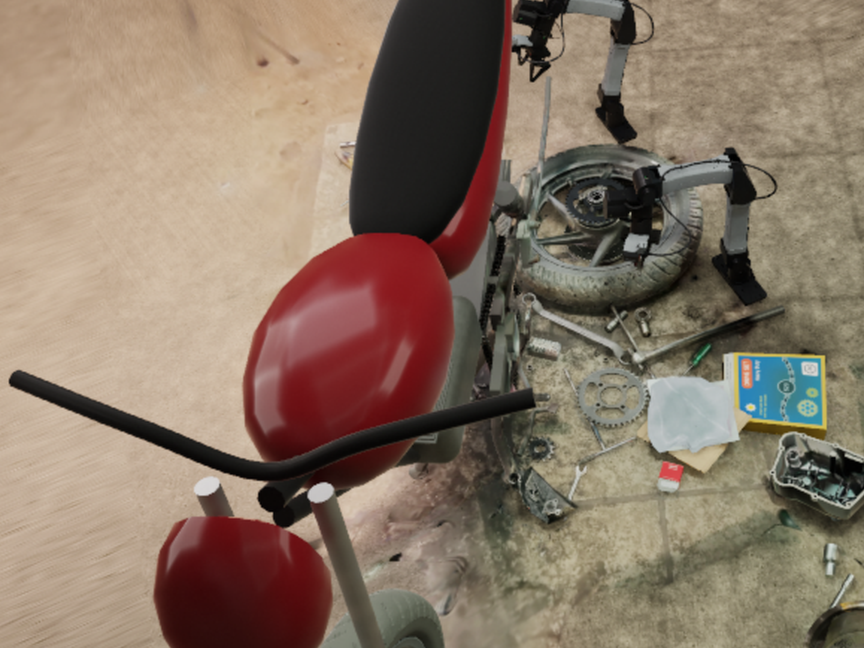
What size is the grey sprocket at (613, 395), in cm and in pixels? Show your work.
Physical span ≈ 18.0 cm
Edges: (579, 406), (642, 387)
Span in pixels = √((642 − 579)² + (406 − 387)²) = 66 px
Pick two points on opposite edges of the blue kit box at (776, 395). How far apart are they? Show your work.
Physical span ≈ 23.2 cm
Edges: (731, 394), (824, 397)
Span in pixels = √((824 − 731)² + (397 − 394)²) = 93 px
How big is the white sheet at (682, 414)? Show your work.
Physical span ≈ 20.7 cm
Edges: (648, 414), (728, 414)
Span in pixels = 728 − 648 = 80 px
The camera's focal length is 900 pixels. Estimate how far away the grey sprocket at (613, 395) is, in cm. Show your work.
Distance from the camera = focal length × physical span ÷ span in pixels = 900 × 18.0 ÷ 66 = 245.5 cm
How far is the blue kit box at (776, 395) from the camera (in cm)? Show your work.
Distance from the camera = focal length × physical span ÷ span in pixels = 900 × 23.2 ÷ 93 = 224.5 cm
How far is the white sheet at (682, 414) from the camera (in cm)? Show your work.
Distance from the camera = focal length × physical span ÷ span in pixels = 900 × 20.7 ÷ 80 = 232.9 cm
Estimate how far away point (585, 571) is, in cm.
213.0
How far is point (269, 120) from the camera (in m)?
3.373
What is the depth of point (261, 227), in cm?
301.0
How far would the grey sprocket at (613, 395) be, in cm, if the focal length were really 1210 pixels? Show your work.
Distance from the camera = focal length × physical span ÷ span in pixels = 1210 × 18.0 ÷ 66 = 330.0 cm
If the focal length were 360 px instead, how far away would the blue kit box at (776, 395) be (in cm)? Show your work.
Distance from the camera = focal length × physical span ÷ span in pixels = 360 × 23.2 ÷ 93 = 89.8 cm
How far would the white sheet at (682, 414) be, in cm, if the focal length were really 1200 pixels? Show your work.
Distance from the camera = focal length × physical span ÷ span in pixels = 1200 × 20.7 ÷ 80 = 310.5 cm
